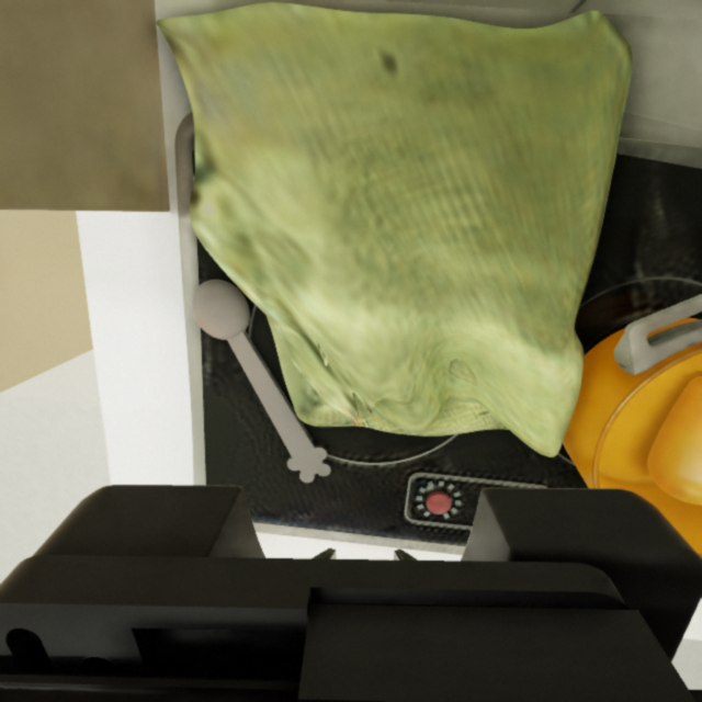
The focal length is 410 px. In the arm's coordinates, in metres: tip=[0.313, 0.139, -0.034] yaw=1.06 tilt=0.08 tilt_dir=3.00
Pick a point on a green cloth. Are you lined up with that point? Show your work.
Green cloth: pixel (338, 166)
Going straight down, the gripper lands at: (368, 474)
Gap right in the picture ≈ -0.010 m
Gap up in the picture ≈ 0.137 m
Picture right, in the arm's axes = (cos(yaw), sin(yaw)) = (cos(1.06), sin(1.06)) = (0.489, 0.872)
Picture up, in the arm's axes = (-sin(yaw), cos(yaw)) = (-0.872, 0.489)
Move = gap right · picture right + gap up · picture up = -0.010 · (0.489, 0.872) + 0.137 · (-0.872, 0.489) = (-0.124, 0.058) m
Target = tip + move = (0.313, 0.139) + (-0.124, 0.058) = (0.189, 0.197) m
Distance to move = √((-0.124)² + 0.058²) = 0.137 m
Lined up (within 0.02 m)? 0.137 ≥ 0.02, so no
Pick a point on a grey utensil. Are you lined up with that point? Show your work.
Grey utensil: pixel (222, 305)
Going straight down, the gripper lands at: (368, 474)
Gap right in the picture ≈ -0.060 m
Gap up in the picture ≈ 0.085 m
Picture right, in the arm's axes = (cos(yaw), sin(yaw)) = (cos(1.06), sin(1.06)) = (0.489, 0.872)
Picture up, in the arm's axes = (-sin(yaw), cos(yaw)) = (-0.872, 0.489)
Move = gap right · picture right + gap up · picture up = -0.060 · (0.489, 0.872) + 0.085 · (-0.872, 0.489) = (-0.103, -0.011) m
Target = tip + move = (0.313, 0.139) + (-0.103, -0.011) = (0.210, 0.128) m
Distance to move = √((-0.103)² + (-0.011)²) = 0.104 m
Lined up (within 0.02 m)? 0.104 ≥ 0.02, so no
